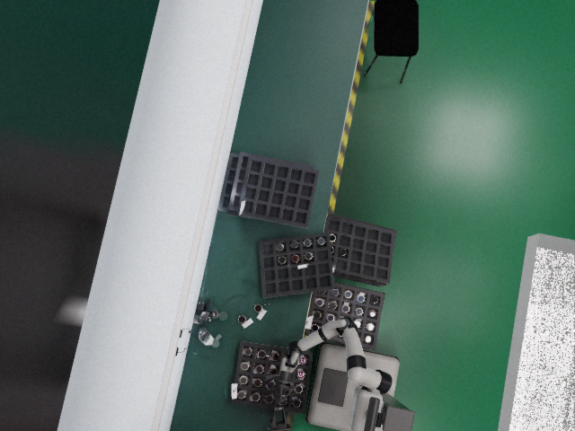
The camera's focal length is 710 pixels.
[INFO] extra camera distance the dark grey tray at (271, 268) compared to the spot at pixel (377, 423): 0.65 m
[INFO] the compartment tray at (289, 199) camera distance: 3.63 m
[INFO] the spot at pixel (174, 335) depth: 3.03 m
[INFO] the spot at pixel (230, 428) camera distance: 3.58 m
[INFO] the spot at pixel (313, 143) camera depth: 3.79 m
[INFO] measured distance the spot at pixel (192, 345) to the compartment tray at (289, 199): 0.90 m
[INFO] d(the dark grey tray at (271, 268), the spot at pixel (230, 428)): 0.83 m
